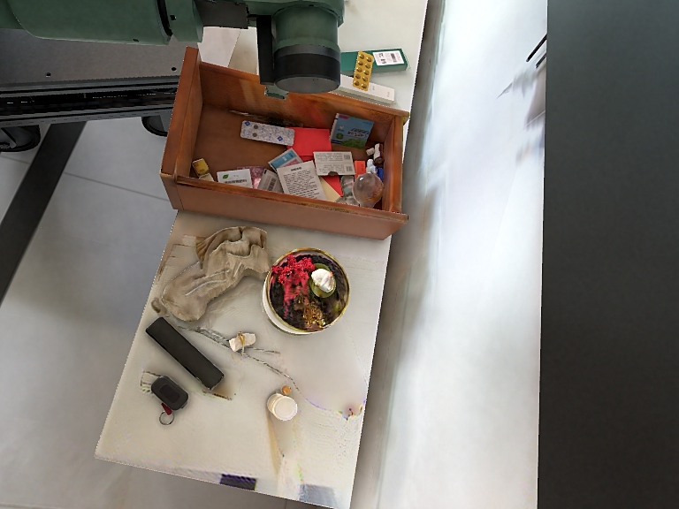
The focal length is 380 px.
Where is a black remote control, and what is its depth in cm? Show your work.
Location: (202, 373)
Edges: (152, 322), (217, 383)
Span in the image = √((217 − 152)² + (383 − 322)²) = 89 px
Physical span ≈ 15.2 cm
Distance from the camera = focal length × physical span / span in the image = 380 × 15.2 / 89 = 64.9 cm
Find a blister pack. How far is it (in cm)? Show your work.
Location: (258, 130)
Edges: (241, 128), (294, 137)
Span in the image = √((294 − 241)² + (137 − 128)²) = 54 px
Physical span ≈ 10.7 cm
Distance from the camera = focal length × physical span / span in the image = 380 × 10.7 / 54 = 75.3 cm
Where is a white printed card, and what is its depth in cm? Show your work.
Location: (326, 163)
Edges: (315, 163), (352, 163)
Span in the image = 352 − 315 = 37 px
Physical span ≈ 7.9 cm
Distance from the camera = focal length × physical span / span in the image = 380 × 7.9 / 37 = 81.1 cm
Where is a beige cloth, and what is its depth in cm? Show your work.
Location: (199, 279)
Edges: (164, 304), (266, 240)
Span in the image = √((266 − 164)² + (304 − 240)²) = 120 px
Physical span ≈ 20.9 cm
Distance from the camera = focal length × physical span / span in the image = 380 × 20.9 / 120 = 66.2 cm
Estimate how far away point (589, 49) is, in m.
0.43
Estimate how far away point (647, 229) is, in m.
0.31
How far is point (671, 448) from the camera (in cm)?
25.7
